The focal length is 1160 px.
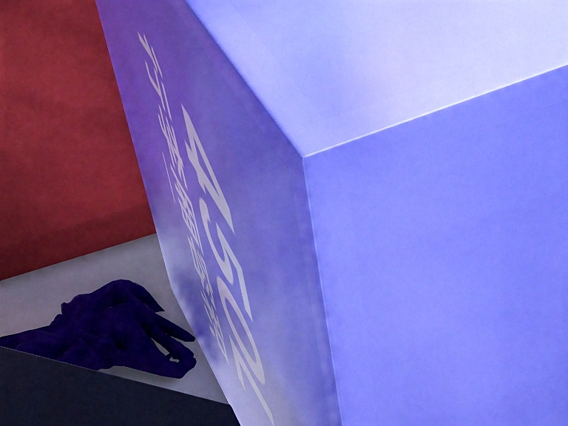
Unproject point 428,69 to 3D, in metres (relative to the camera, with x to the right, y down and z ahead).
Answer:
(0.067, -0.066, 0.537)

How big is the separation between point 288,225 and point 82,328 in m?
0.574

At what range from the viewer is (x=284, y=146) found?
0.520m

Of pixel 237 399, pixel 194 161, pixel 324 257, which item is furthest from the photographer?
pixel 237 399

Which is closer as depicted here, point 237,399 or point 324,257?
point 324,257

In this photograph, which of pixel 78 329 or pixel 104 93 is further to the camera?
pixel 104 93

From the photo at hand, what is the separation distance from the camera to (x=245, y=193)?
64.3 centimetres

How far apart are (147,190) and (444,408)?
20.06 inches

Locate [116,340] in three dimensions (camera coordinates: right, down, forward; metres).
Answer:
(-0.159, 0.121, 1.101)

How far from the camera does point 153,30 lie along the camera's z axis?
745mm

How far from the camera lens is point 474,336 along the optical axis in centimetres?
61.1

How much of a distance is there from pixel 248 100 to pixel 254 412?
0.410 meters

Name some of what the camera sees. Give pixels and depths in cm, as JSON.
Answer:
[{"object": "dark purple cloth", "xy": [104, 315], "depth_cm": 111.5}]

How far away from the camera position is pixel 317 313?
1.882ft

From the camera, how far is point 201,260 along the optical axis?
0.900 metres

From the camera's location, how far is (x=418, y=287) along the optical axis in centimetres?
57.3

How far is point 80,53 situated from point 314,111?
0.702m

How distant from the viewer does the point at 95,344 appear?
1.086 meters
